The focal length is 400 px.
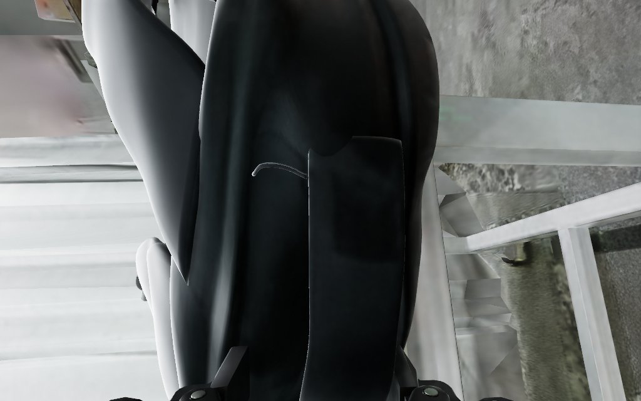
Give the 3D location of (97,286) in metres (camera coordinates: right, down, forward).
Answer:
(-0.727, 0.281, 1.323)

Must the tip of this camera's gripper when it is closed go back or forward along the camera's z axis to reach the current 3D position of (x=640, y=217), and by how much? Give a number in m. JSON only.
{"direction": "forward", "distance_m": 0.743}

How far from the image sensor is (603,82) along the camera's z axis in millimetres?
1002

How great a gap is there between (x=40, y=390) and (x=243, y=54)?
143.8 cm

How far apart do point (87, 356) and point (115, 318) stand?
127 millimetres

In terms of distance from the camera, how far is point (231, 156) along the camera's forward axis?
0.459 ft

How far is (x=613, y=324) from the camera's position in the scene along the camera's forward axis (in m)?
0.98

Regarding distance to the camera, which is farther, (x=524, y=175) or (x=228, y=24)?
(x=524, y=175)

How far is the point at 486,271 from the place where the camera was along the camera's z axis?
1.46 metres

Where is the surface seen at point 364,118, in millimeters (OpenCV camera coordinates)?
(14, -27, 133)

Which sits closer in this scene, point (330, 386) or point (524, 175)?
point (330, 386)

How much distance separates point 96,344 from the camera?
1235mm

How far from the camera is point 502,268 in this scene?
140.3 cm

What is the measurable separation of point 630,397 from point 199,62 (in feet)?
3.98

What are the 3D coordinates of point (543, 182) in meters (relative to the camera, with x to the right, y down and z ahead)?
(0.664, -0.055, 1.209)

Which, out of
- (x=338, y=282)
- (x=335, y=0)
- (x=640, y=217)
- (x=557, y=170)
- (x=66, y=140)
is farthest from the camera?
(x=66, y=140)

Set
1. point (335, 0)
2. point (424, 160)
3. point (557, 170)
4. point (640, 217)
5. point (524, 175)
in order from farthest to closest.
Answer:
point (524, 175) > point (557, 170) > point (640, 217) > point (335, 0) > point (424, 160)

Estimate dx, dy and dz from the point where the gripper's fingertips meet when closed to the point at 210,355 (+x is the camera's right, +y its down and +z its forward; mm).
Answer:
(-45, -2, 5)

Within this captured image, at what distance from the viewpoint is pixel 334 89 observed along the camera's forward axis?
0.433 feet

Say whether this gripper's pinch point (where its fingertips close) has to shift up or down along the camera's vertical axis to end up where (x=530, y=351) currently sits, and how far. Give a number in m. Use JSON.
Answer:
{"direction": "down", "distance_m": 0.406}

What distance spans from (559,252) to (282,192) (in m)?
1.24

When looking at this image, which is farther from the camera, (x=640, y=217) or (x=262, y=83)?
(x=640, y=217)

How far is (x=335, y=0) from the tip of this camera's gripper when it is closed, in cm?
15.4

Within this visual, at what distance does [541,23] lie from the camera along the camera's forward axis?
3.952 feet

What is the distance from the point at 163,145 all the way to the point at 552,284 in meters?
1.28

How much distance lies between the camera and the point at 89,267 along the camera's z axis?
4.610 feet

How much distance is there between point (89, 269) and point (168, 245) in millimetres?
1465
